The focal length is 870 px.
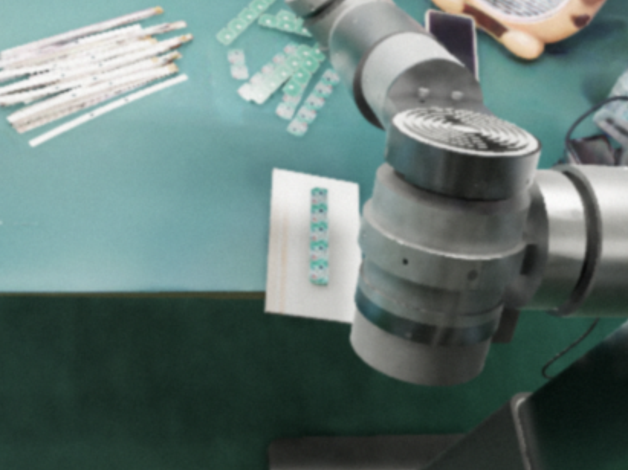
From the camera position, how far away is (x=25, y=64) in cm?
118.8

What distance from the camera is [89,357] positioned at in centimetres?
177.3

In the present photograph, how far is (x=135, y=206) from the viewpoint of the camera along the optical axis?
112.5 centimetres

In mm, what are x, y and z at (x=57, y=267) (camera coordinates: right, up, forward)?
(-316, -40, 1055)

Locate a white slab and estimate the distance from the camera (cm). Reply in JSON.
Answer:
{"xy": [346, 251], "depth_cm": 116.1}

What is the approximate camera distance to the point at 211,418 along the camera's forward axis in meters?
1.771

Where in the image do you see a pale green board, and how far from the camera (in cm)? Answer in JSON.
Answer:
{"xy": [268, 84], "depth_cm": 127.6}

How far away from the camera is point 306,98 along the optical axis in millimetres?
1289

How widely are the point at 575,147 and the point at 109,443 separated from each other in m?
1.042

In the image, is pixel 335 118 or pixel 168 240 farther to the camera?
pixel 335 118

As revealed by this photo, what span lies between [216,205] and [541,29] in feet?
2.008

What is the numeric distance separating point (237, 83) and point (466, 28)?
1.297ft

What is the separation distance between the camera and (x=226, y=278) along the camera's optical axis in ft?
3.622

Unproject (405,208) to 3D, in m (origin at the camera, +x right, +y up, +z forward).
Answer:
(0.054, 0.016, 0.525)

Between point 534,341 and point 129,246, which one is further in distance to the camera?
point 534,341

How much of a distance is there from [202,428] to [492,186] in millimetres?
1357

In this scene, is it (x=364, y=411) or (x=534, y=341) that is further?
(x=534, y=341)

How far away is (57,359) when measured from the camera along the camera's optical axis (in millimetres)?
1755

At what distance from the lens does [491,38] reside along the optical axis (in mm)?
1447
